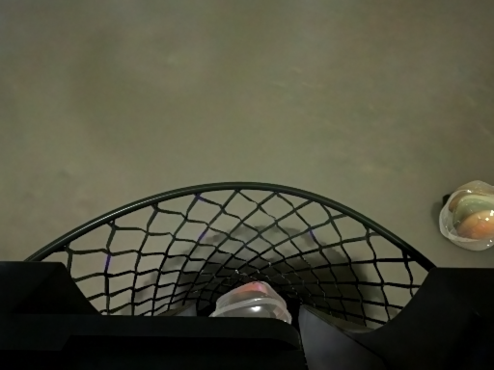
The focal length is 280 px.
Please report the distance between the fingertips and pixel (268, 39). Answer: About 24.6cm.
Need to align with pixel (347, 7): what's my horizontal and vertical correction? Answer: Right 10.3cm / up 16.5cm.
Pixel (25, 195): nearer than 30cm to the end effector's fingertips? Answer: Yes.
